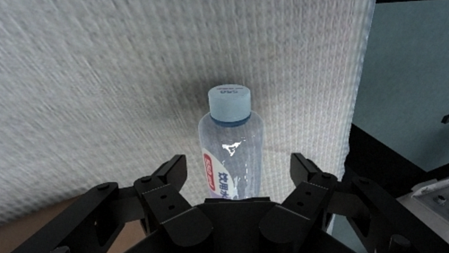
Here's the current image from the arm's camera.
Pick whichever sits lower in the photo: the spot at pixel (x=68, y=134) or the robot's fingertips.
In the photo, the robot's fingertips appear lower than the spot at pixel (x=68, y=134).
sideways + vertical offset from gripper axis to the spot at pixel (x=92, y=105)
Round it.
It's 12 centimeters to the left and 5 centimeters up.
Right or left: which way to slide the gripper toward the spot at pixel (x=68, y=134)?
Left!
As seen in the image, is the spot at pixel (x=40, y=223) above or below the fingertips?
In the image, the spot at pixel (x=40, y=223) is below the fingertips.
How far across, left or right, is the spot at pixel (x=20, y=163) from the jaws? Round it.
Just about 19 centimeters to the left.
